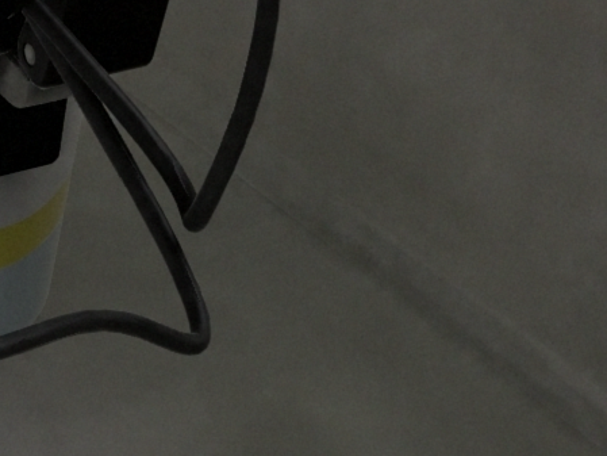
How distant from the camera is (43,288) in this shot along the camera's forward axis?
0.98 m

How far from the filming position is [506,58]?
3.313 feet

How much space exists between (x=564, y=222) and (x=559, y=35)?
0.05 m

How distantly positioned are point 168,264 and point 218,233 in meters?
0.23

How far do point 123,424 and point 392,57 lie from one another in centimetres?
11.5

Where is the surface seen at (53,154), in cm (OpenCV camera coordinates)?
(-5.6, -1.6, 93.2)

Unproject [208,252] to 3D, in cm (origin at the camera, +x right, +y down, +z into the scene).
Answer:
(-2.4, 0.6, 106.5)

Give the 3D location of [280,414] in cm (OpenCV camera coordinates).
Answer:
(-0.6, 4.6, 102.3)

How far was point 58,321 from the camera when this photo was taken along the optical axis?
784 millimetres

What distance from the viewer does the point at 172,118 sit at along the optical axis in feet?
3.61

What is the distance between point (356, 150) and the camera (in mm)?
1063

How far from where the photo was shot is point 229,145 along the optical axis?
0.82 meters

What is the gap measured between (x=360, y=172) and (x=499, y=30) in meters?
0.07

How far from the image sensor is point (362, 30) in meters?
1.04

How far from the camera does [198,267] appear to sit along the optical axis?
1.06 metres

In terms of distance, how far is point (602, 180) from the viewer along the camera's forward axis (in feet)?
3.29

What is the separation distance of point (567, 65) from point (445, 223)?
0.07 meters
